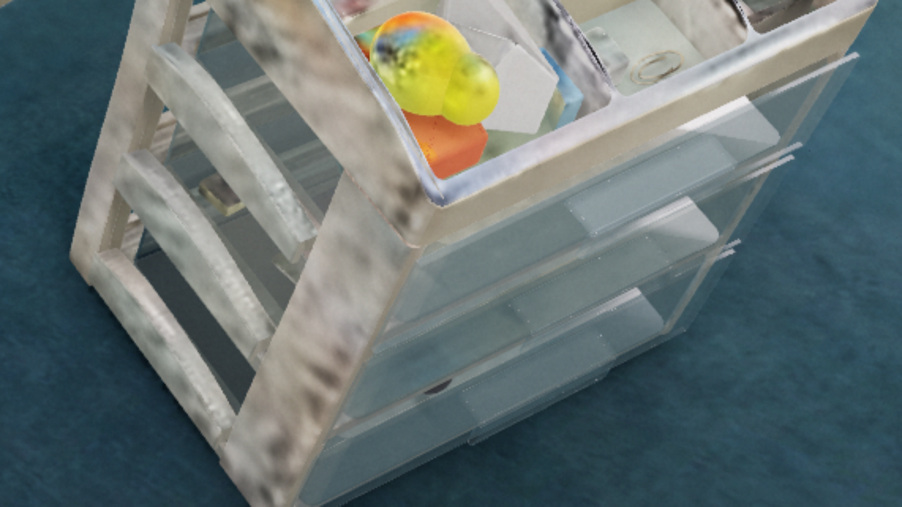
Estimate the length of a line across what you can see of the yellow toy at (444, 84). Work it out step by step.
Physical span ≈ 4.5 cm
Edges: (383, 23), (481, 121)
Span in pixels = √((481 − 383)² + (121 − 23)²) = 139 px
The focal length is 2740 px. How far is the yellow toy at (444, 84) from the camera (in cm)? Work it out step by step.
Depth = focal length × physical span / span in pixels = 2740 × 4.5 / 139 = 88.7 cm
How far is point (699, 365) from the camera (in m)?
1.117
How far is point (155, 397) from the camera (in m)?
1.043
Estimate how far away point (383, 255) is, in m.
0.896
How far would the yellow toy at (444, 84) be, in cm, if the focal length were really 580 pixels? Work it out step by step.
Depth = focal length × physical span / span in pixels = 580 × 4.5 / 139 = 18.8 cm
